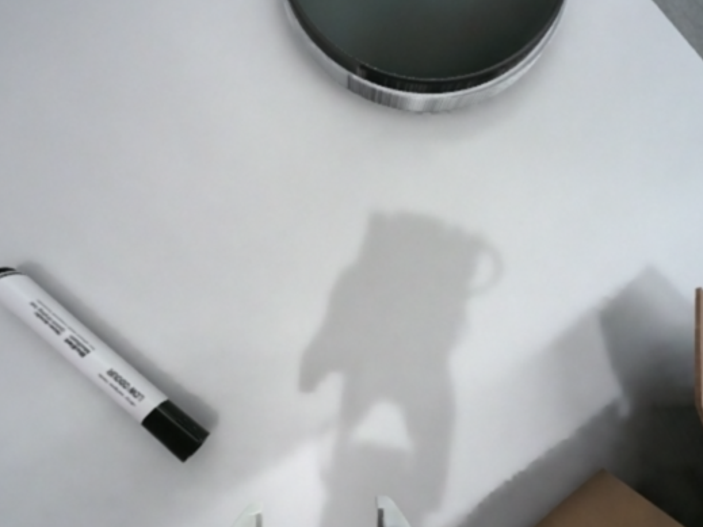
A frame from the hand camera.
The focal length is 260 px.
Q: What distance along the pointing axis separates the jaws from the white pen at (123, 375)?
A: 37 mm
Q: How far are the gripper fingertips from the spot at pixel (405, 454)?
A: 61 mm
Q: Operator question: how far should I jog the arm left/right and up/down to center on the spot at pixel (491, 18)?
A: 83 mm right, 235 mm up
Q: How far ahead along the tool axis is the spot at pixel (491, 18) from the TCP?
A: 59 mm
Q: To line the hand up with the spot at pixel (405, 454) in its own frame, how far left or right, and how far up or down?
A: 34 mm right, 16 mm down
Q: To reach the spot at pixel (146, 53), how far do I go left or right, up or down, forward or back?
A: 125 mm left, 225 mm up, 71 mm forward
